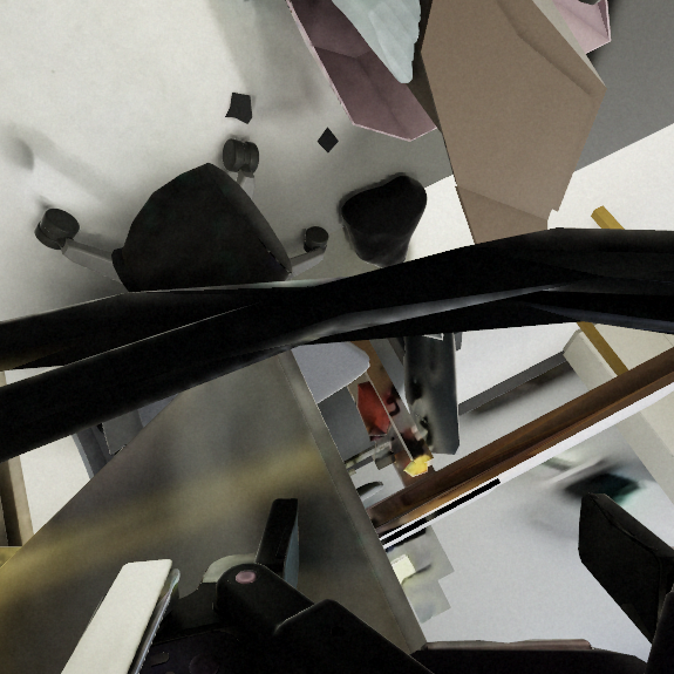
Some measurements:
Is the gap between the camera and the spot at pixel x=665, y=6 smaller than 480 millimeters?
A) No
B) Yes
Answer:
A) No
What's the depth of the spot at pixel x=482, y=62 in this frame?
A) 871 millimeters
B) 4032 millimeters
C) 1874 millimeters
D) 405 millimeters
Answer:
D) 405 millimeters
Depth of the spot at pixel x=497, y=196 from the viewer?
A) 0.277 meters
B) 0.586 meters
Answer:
B) 0.586 meters
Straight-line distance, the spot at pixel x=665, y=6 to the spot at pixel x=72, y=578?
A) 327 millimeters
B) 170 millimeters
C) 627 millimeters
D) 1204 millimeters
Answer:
D) 1204 millimeters
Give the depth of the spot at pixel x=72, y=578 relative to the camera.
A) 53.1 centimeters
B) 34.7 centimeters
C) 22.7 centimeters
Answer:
C) 22.7 centimeters
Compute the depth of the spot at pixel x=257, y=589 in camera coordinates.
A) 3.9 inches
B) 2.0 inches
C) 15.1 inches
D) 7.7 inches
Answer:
A) 3.9 inches
